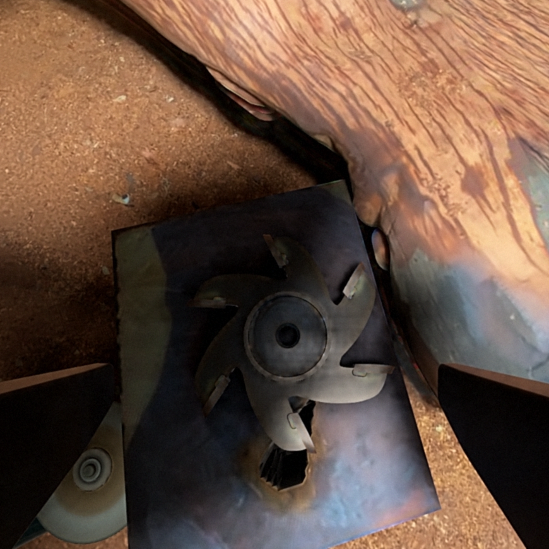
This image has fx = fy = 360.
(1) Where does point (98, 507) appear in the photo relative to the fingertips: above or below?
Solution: below
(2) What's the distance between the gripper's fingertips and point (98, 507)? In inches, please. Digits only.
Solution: 10
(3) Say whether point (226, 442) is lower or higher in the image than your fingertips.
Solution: lower
